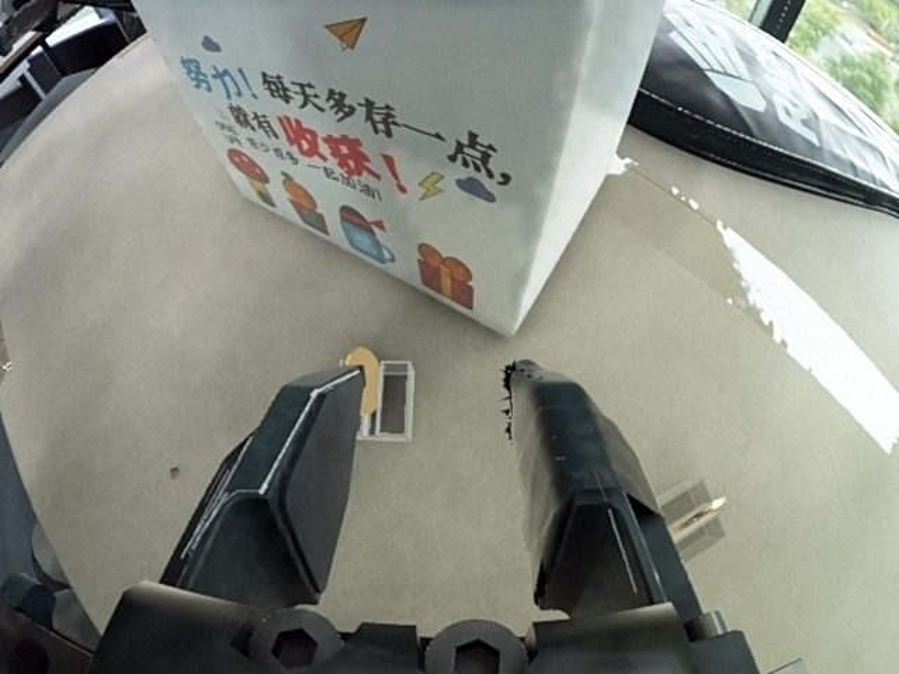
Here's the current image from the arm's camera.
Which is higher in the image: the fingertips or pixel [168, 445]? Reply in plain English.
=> In the image, the fingertips appear higher than pixel [168, 445].
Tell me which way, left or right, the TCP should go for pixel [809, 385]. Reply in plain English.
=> Pixel [809, 385] lies to the gripper's right.
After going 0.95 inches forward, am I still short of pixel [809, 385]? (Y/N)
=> Y
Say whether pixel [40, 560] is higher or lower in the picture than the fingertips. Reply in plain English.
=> Pixel [40, 560] is lower in the picture.
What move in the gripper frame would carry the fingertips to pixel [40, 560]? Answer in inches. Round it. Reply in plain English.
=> The fingertips will meet pixel [40, 560] after a gripper-frame move of 15 inches left, 9 inches down and 1 inch forward.
